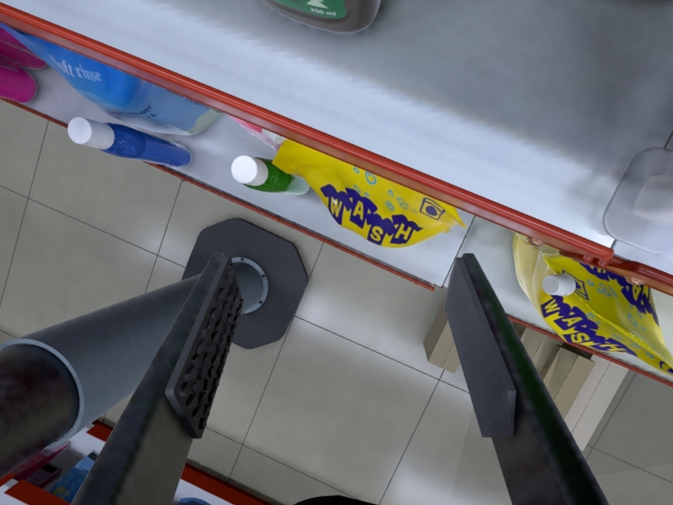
* **larger camera distance the surface at (411, 430) or the surface at (37, 413):** The surface at (411, 430)
* **the blue disinfectant bottle at (153, 147) depth (from camera):** 464 millimeters
* **nearer the camera, the surface at (653, 213) or the surface at (594, 471):** The surface at (653, 213)
* **distant one of the surface at (16, 382), the surface at (228, 428):** The surface at (228, 428)
* **the surface at (73, 56) depth (from camera):** 368 millimeters
